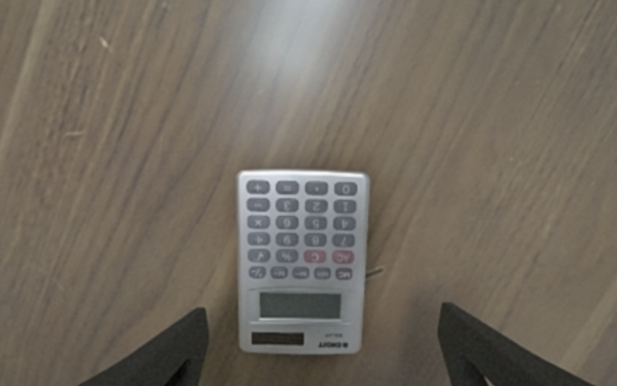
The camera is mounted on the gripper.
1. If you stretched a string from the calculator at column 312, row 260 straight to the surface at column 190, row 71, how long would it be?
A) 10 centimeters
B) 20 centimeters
A
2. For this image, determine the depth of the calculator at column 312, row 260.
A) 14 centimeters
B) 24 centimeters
A
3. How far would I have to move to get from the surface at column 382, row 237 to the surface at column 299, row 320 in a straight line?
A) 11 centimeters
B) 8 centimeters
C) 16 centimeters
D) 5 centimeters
D
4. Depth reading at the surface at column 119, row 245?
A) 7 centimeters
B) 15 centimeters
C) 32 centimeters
B
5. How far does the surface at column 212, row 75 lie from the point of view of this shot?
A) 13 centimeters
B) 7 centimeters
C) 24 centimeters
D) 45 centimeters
A
